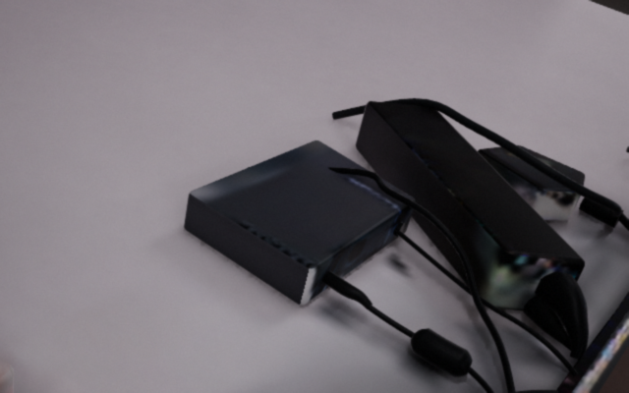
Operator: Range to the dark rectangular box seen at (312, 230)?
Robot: 0.462 m
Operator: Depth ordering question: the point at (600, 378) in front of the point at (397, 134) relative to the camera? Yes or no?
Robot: yes
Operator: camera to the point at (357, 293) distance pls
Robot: 0.439 m
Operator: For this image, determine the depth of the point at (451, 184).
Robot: 0.517 m
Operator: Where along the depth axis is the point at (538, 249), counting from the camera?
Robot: 0.469 m
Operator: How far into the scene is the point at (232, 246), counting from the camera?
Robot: 0.461 m
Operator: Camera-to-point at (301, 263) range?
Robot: 0.433 m
